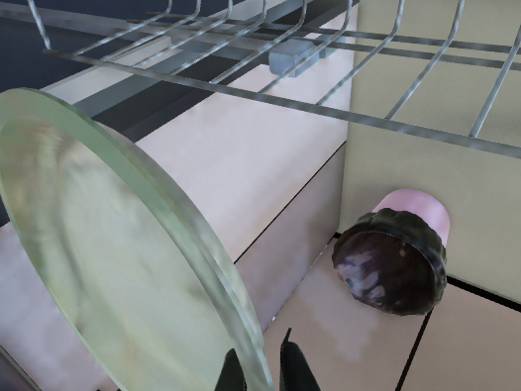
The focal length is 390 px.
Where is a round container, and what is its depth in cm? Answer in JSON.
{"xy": [390, 247], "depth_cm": 98.2}
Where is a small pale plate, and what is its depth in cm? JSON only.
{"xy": [131, 243], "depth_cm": 12.3}
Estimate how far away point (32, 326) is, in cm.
37.5
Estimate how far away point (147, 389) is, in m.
0.153
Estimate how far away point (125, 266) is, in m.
0.135
